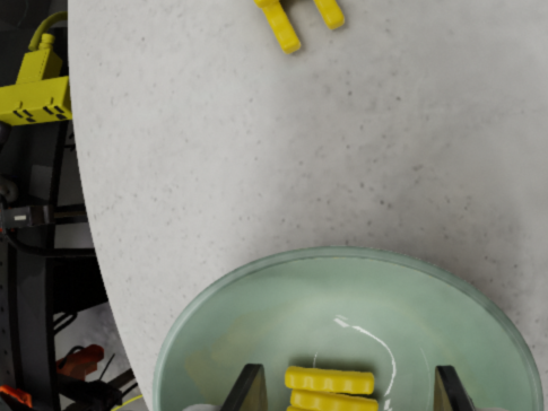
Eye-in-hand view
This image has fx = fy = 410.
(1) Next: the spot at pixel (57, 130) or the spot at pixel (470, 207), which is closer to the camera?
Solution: The spot at pixel (470, 207)
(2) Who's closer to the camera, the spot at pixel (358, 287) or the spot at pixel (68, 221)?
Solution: The spot at pixel (358, 287)
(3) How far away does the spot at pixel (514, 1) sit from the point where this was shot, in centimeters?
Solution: 20.3 centimetres
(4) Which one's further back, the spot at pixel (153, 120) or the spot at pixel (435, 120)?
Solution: The spot at pixel (153, 120)
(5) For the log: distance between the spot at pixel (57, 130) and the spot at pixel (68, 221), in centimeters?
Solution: 10.1 centimetres
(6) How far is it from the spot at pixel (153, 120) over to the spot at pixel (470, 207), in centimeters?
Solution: 20.4 centimetres
